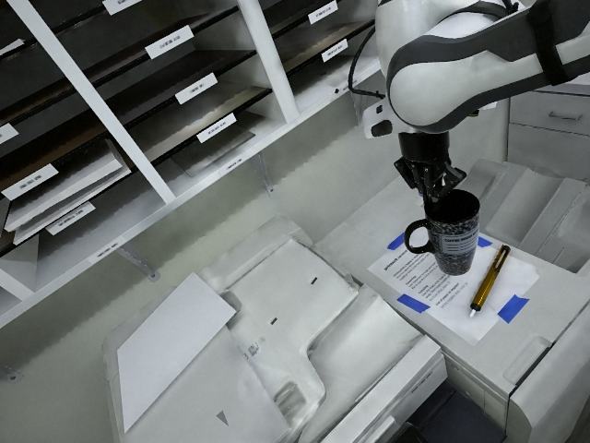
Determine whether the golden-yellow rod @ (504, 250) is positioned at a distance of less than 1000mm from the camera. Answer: Yes.
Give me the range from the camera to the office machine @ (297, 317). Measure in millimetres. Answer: 640mm.
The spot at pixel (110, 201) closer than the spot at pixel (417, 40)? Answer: No.
